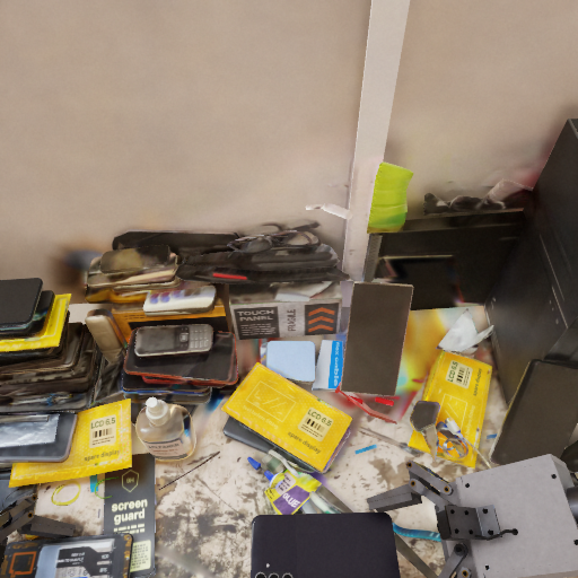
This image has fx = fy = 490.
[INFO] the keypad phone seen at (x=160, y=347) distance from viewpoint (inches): 27.2
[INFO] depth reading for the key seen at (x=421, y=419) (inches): 26.7
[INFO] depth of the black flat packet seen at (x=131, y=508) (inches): 24.7
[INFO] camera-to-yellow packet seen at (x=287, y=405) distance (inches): 26.9
